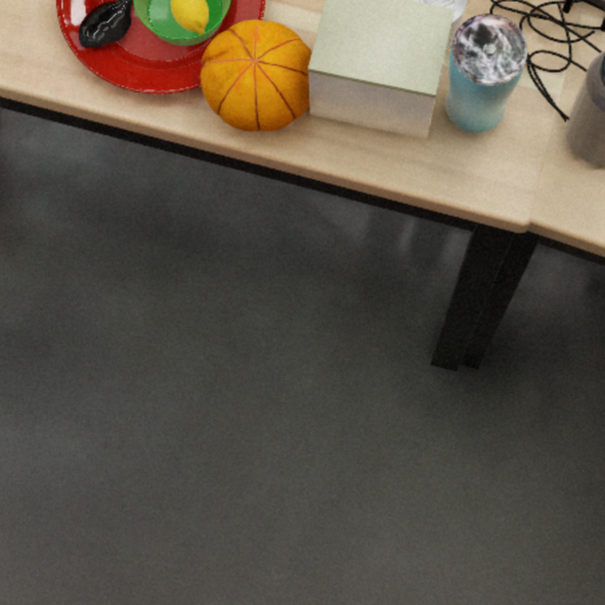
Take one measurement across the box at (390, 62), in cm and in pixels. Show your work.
Physical span ≈ 15.0 cm
Edge pixels: (313, 46), (441, 74)
Span in pixels = sqrt((441 - 313)^2 + (74 - 46)^2) = 131 px
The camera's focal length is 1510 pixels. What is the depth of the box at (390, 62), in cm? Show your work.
Distance = focal length * physical span / span in pixels = 1510 * 15.0 / 131 = 172.9 cm
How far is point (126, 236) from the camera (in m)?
2.804
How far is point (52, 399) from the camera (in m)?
2.705
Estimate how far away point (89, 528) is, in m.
2.638
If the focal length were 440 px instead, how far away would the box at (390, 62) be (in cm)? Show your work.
Distance = focal length * physical span / span in pixels = 440 * 15.0 / 131 = 50.4 cm
